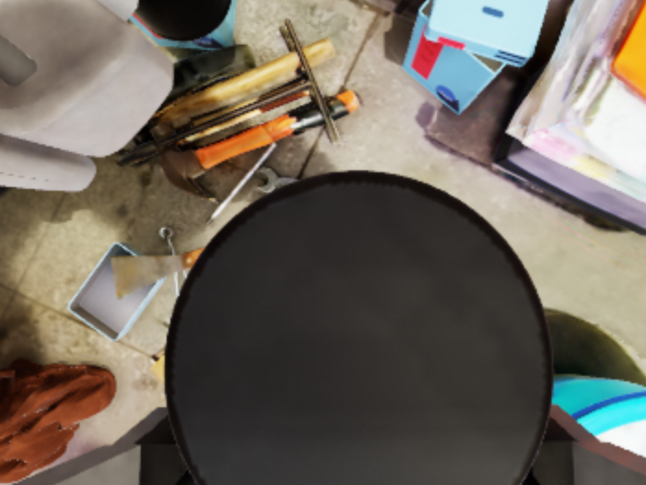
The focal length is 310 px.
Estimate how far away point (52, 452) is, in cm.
42.4
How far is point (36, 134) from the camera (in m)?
0.14
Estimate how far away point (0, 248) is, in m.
0.45
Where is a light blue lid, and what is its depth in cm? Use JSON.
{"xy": [496, 19], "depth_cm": 32.1}
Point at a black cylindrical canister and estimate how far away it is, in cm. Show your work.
Pixel: (408, 347)
Edge pixels: (165, 360), (553, 360)
Apparent span = 553 − 165 = 388 px
Real span ≈ 7.8 cm
Depth = focal length × real span ÷ apparent span = 310 × 7.8 ÷ 388 = 6.2 cm
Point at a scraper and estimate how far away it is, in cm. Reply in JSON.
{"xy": [141, 274], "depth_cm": 42.9}
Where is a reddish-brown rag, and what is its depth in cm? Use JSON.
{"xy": [28, 421], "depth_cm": 41.4}
